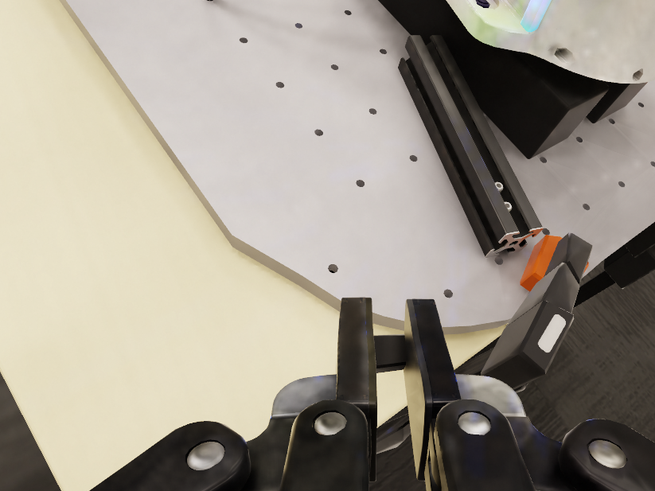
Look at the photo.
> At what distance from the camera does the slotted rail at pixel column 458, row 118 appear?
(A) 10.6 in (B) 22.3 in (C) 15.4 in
A
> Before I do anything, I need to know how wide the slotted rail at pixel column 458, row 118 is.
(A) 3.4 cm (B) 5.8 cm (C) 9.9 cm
A
